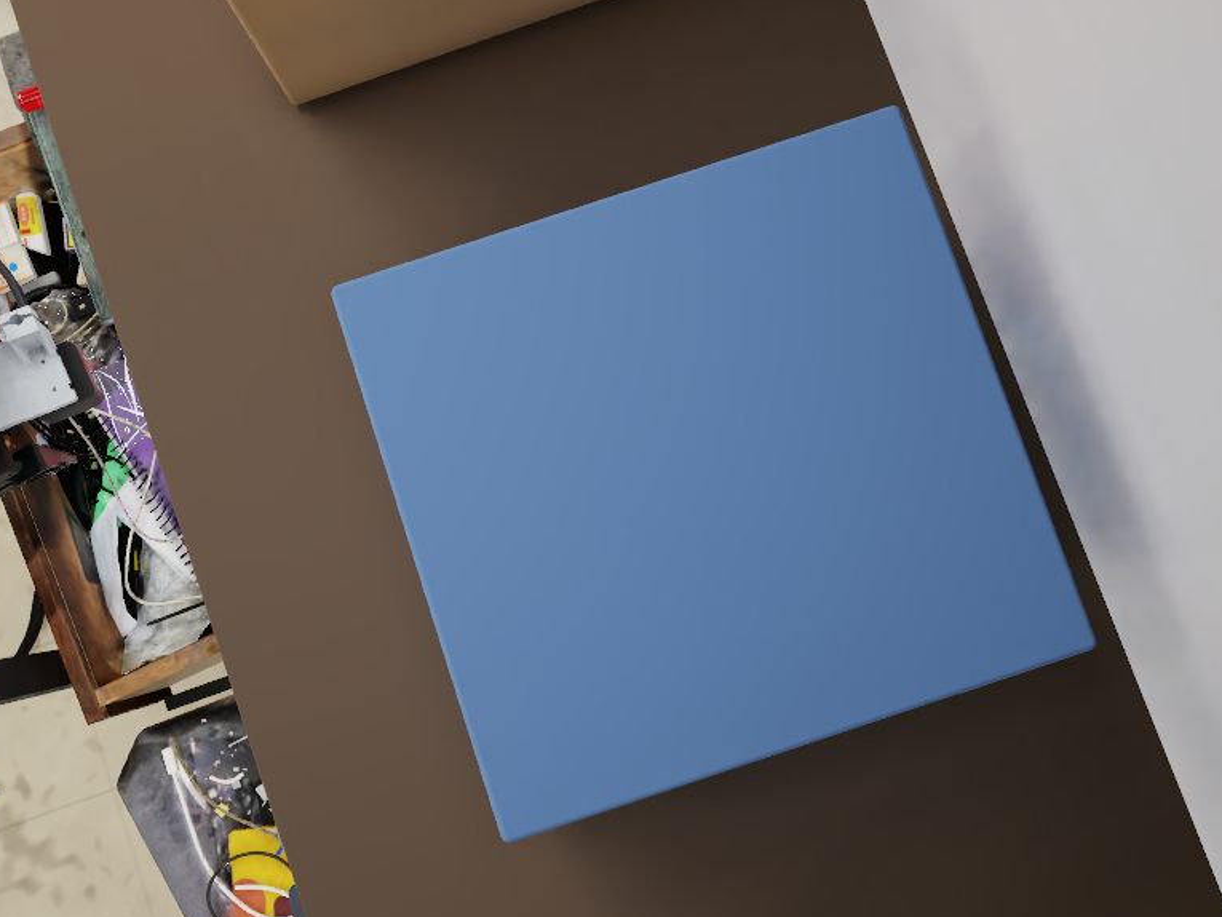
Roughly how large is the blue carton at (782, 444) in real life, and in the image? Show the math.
True size ≈ 17.8 cm
Endpoints: (417, 566), (996, 373)
Apparent size = √((996 − 417)² + (566 − 373)²) = 610 px
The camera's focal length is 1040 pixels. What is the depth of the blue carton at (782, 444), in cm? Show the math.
Depth = focal length × true size / apparent size = 1040 × 17.8 / 610 = 30.3 cm
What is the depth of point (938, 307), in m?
0.31
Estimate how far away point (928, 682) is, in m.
0.30
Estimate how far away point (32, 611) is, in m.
1.74
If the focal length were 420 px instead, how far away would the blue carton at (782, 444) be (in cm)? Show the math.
Depth = focal length × true size / apparent size = 420 × 17.8 / 610 = 12.3 cm
